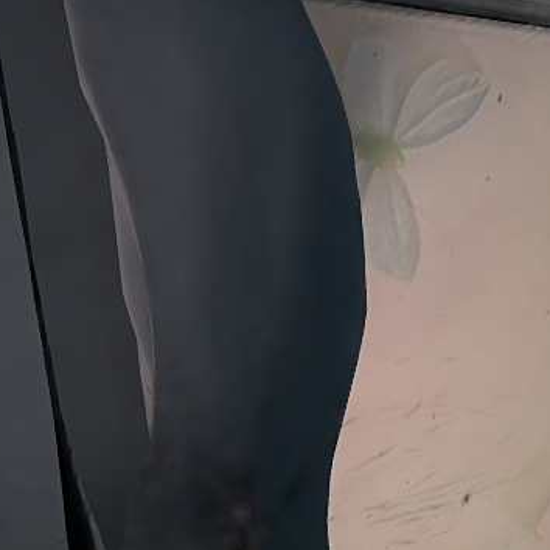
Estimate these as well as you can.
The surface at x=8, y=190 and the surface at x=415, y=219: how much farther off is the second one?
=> 0.164 m
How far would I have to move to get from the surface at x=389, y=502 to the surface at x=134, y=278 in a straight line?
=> 0.281 m
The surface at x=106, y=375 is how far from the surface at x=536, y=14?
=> 0.273 m
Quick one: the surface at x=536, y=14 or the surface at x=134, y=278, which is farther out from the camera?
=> the surface at x=536, y=14
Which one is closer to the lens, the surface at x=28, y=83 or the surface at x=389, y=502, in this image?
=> the surface at x=28, y=83
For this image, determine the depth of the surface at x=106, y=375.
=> 0.166 m
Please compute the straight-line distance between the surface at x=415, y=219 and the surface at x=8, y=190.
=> 0.204 m
